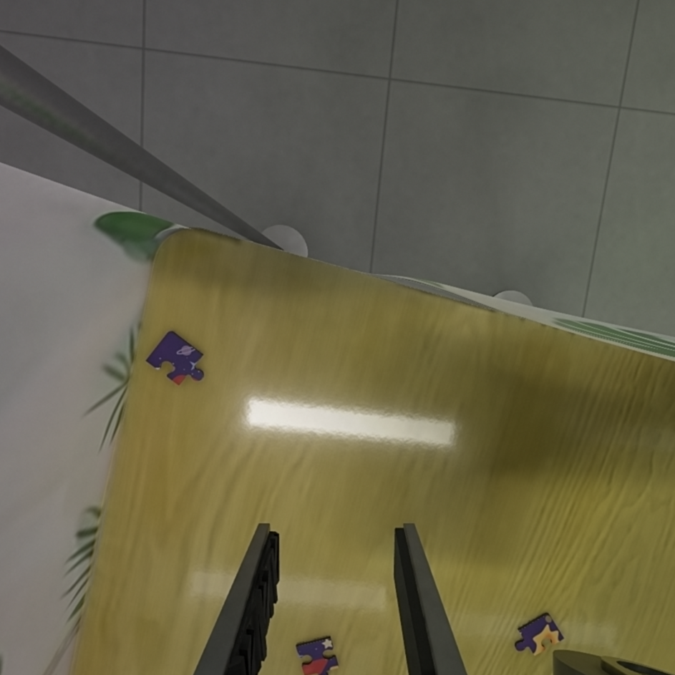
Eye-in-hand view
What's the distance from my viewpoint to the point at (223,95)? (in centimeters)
Approximately 95.2 centimeters.
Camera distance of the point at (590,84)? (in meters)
Approximately 0.960 meters.
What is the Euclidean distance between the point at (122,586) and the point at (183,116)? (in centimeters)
Approximately 100.7 centimeters.
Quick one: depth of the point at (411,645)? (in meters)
Approximately 0.093 meters.
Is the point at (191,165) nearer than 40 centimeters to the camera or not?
No.
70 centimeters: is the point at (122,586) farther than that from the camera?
No.
